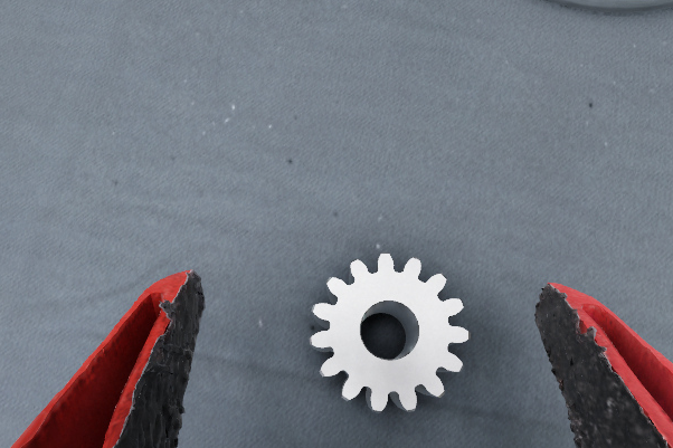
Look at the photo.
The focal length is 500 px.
Straight-line range from the fingertips to point (339, 306): 2.8 cm.
From the hand's current position, the silver gear at (417, 313) is to the right.
Measured sideways from the fingers, the position of point (570, 34) is 7.6 cm right.
The arm's lateral step to align the jaws with point (210, 358) is 4.7 cm left.
In the gripper's forward direction, the gap from the tips to the silver gear at (417, 313) measures 2.1 cm.
In camera coordinates, point (210, 358) has a depth of 15.6 cm.
